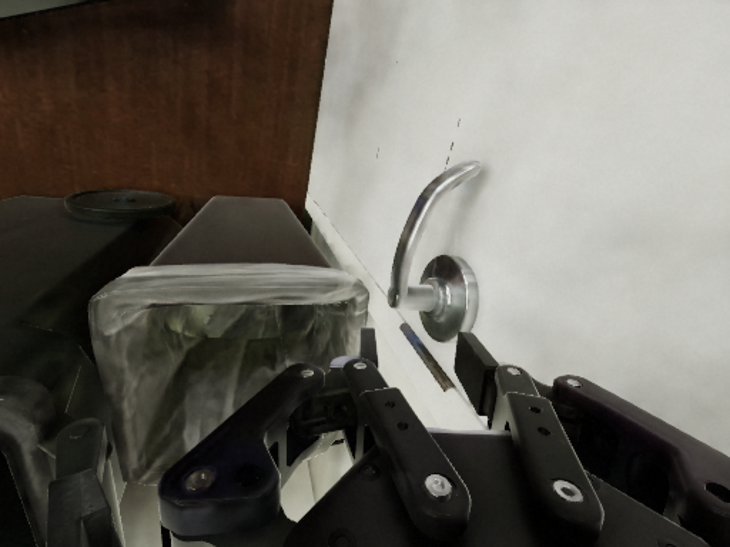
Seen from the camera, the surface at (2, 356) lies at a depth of 13.3 inches.
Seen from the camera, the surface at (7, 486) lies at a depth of 23.8 inches.
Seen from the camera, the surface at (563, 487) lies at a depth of 2.6 inches.
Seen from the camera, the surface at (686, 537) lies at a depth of 2.5 inches.
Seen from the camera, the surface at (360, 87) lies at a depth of 25.8 inches.
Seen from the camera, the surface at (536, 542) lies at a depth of 2.4 inches.
